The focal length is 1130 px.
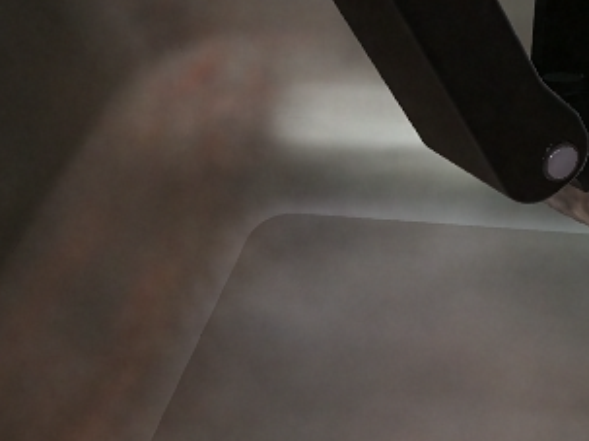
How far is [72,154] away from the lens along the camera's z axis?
0.331 meters

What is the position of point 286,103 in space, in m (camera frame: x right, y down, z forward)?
(-0.002, -0.037, 0.363)

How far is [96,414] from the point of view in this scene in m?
0.309

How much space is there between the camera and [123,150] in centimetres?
34.9

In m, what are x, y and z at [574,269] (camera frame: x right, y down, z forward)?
(0.077, 0.013, 0.305)

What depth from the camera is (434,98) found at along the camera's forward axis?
15.2 cm

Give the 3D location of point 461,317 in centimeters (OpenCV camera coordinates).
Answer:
(4.5, 2.6, 30.4)

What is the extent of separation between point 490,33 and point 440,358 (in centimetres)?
16.6

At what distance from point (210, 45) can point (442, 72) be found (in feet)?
0.735

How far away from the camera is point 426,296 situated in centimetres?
31.3

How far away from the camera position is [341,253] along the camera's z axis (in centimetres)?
33.2

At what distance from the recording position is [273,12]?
350 millimetres

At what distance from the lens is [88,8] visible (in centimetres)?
33.2

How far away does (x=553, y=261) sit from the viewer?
1.014 ft
